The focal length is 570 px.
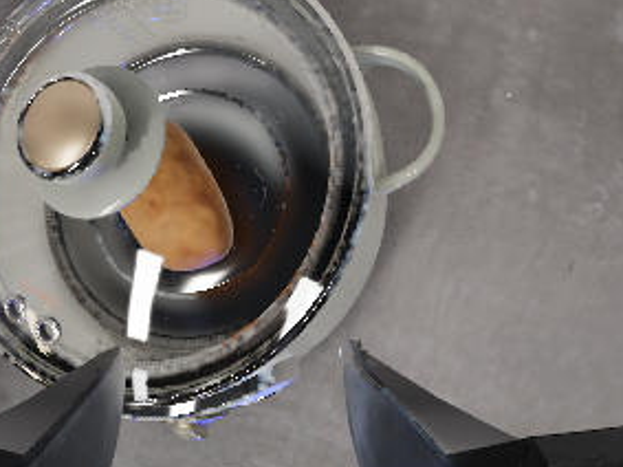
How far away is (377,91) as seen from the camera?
1.275 feet

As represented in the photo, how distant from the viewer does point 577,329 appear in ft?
1.16

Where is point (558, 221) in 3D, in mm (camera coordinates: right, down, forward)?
(166, -9, 363)

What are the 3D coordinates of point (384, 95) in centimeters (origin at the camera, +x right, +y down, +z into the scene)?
(5.1, -9.5, 38.8)

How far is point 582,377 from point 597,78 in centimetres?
20.7

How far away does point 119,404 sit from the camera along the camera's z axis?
0.390 ft

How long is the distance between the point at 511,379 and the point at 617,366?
0.253 feet

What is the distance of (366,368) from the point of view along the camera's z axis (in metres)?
0.12

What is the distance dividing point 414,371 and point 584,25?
0.28 metres

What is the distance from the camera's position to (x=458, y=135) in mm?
378

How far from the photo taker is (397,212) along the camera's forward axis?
1.242 ft

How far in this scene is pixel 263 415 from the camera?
377 mm

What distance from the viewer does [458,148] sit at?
377 mm
